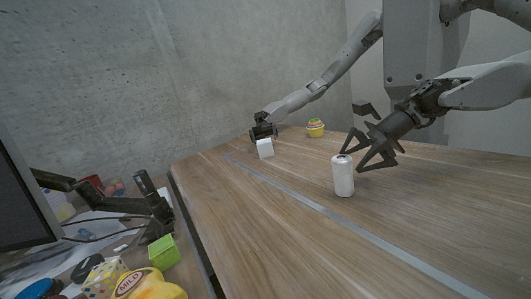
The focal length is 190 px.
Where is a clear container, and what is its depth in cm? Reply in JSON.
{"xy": [119, 184], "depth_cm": 85.7}
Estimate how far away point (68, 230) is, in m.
0.733
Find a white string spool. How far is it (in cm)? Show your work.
Position in the image: (342, 170)
Endpoints: (341, 154), (344, 197)
Apparent span = √((344 − 341)² + (197 − 154)²) = 43 px
Physical span ≈ 11.0 cm
Distance from the camera = focal length × physical span ÷ apparent span = 190 × 11.0 ÷ 43 = 48.6 cm
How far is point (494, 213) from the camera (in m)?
0.357
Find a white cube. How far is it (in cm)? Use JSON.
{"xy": [263, 148], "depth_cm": 83.2}
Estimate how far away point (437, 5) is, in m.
0.730
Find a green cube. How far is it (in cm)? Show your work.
Position in the image: (162, 258)
Endpoints: (156, 240), (171, 266)
Apparent span = √((171 − 156)² + (266 − 240)²) = 30 px
Physical span ≈ 7.2 cm
Distance from the camera = focal length × physical span ÷ apparent span = 190 × 7.2 ÷ 30 = 45.6 cm
